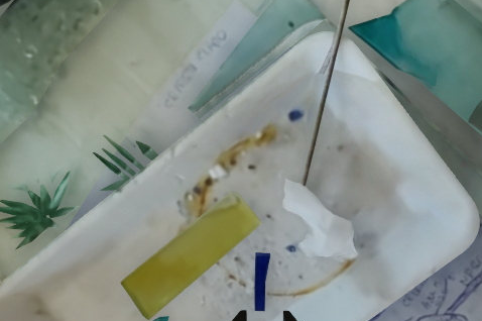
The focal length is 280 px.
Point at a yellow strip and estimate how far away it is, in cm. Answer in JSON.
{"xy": [236, 219], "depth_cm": 17.0}
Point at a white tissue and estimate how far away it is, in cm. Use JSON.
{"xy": [302, 203], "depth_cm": 16.8}
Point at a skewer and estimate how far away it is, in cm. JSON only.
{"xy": [307, 172], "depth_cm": 16.8}
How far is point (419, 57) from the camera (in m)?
0.17
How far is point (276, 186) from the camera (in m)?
0.17
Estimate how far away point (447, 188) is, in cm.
16.0
